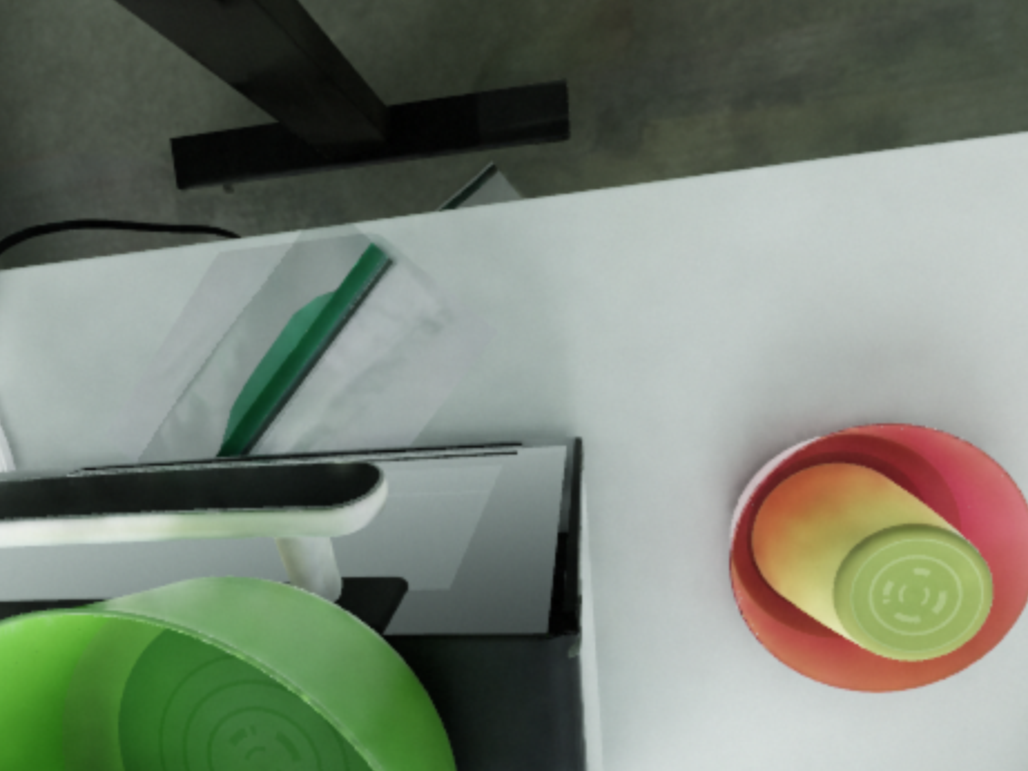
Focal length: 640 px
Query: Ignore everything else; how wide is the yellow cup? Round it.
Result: Roughly 6 centimeters
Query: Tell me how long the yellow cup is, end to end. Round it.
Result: Roughly 10 centimeters
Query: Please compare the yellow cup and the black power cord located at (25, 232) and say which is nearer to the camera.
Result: The yellow cup
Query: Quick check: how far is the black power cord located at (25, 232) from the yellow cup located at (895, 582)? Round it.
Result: Roughly 49 centimeters
